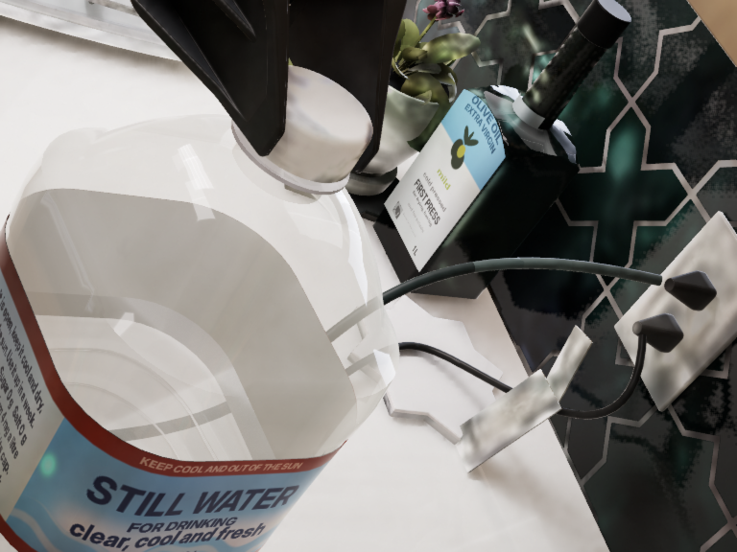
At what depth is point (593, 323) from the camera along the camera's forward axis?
1.01 m

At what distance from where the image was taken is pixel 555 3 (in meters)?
1.11

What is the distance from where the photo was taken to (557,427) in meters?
1.02

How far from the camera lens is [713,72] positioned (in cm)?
94.2

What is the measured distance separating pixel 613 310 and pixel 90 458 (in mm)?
639

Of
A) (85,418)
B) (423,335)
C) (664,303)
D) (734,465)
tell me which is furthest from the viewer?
(423,335)

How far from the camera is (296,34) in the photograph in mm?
466

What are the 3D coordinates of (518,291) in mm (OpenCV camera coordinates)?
(128, 13, 1090)

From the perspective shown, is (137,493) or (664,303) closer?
(137,493)

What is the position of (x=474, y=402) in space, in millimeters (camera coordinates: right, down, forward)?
(81, 97, 987)

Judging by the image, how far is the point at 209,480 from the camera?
43.5 cm

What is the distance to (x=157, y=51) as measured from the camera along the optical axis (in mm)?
1100

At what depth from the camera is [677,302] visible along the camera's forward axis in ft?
3.05

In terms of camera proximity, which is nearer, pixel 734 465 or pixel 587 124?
pixel 734 465

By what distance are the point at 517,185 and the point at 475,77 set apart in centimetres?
22.3

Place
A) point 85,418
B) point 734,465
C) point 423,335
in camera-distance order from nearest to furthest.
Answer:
point 85,418, point 734,465, point 423,335

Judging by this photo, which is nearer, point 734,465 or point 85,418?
point 85,418

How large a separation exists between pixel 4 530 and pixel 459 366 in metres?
0.57

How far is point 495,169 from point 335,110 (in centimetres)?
56.6

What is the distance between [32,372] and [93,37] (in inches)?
27.18

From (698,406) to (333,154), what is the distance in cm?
56.8

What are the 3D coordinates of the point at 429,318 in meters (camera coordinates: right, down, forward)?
(0.049, 0.034, 1.034)

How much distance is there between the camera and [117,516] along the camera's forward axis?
43.2cm
